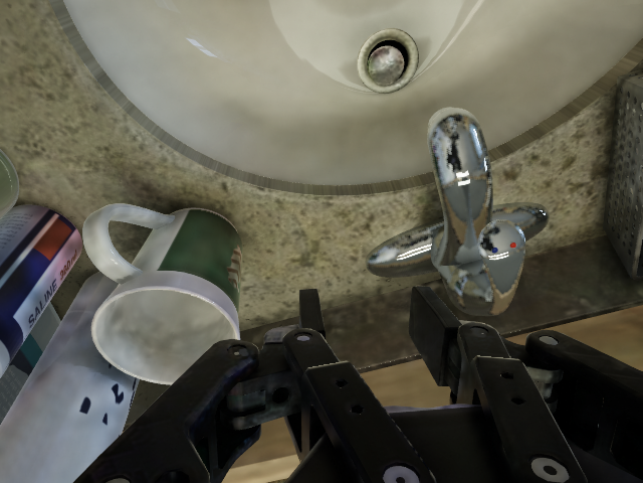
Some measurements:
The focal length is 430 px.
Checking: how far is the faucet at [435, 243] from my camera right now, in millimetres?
356 millimetres
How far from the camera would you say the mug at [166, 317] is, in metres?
0.335 metres
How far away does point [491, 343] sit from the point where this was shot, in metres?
0.120 metres
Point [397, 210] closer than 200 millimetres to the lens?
no
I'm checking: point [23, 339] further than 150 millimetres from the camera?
yes
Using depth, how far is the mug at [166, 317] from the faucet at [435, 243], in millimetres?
224 millimetres
